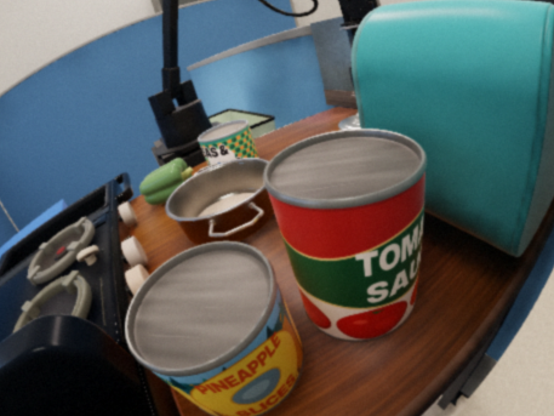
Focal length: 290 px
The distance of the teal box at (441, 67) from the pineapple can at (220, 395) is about 16.0 cm.
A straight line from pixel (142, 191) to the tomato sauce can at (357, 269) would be 28.6 cm long.
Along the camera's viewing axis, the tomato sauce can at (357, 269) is 9.9 cm out.
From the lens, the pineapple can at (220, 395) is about 9.0 cm away.
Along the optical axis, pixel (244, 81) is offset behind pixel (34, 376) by 69.6 cm.
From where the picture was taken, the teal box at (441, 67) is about 10.0 cm away.
